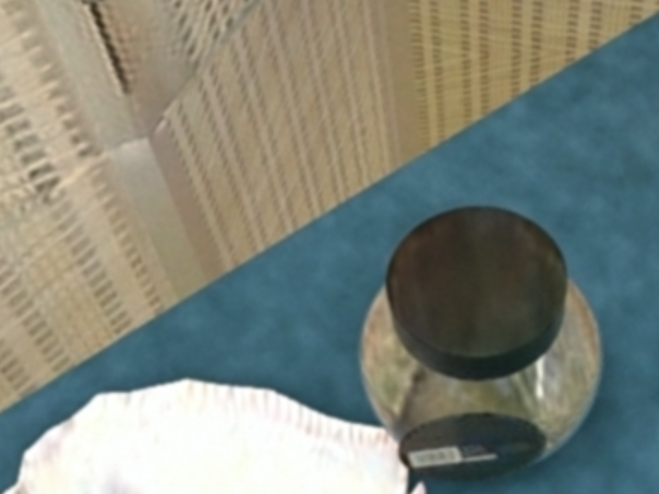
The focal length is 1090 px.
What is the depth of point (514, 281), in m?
0.388
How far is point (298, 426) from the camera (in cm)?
45.3
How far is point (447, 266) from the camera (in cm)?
39.4
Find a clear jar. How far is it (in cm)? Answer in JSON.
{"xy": [510, 437], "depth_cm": 41.1}
